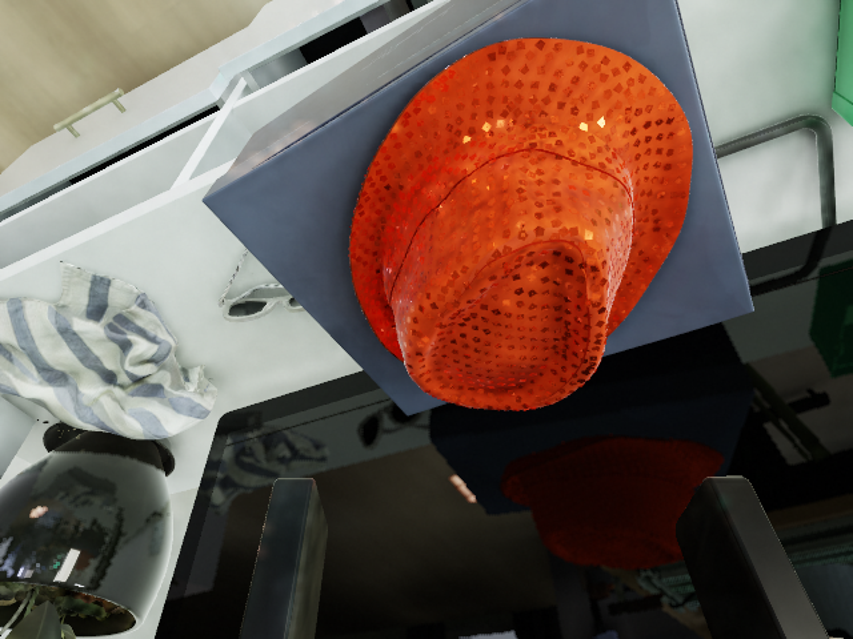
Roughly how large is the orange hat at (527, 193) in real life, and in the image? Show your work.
True size ~ 21.9 cm
Edge pixels: (412, 379), (617, 50)
Apparent size = sqrt((617 - 412)**2 + (379 - 50)**2) = 388 px
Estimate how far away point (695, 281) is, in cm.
38.3
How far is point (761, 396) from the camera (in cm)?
41.4
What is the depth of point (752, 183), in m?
0.49
